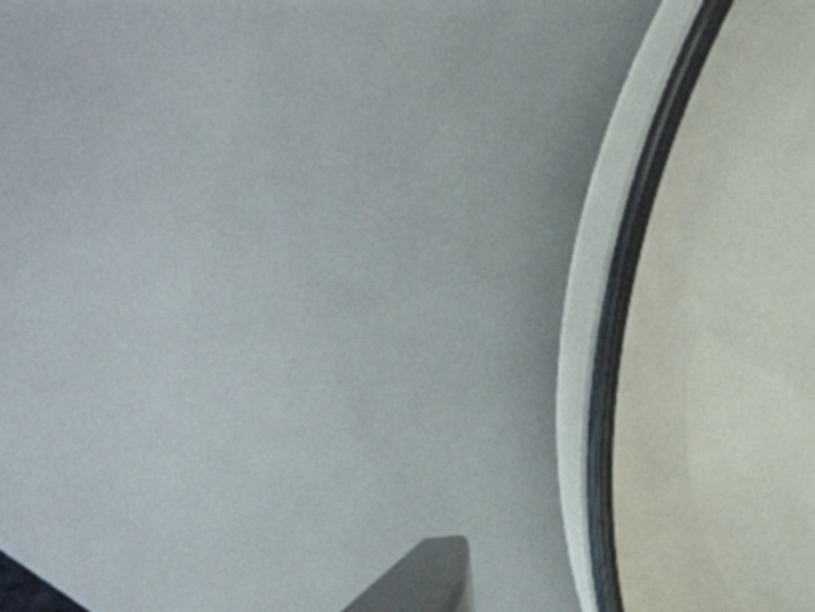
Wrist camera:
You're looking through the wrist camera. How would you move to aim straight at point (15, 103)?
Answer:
Left 0.061m, then up 0.040m
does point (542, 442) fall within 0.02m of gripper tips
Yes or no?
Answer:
No
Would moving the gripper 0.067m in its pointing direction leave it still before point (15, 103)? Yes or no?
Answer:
No
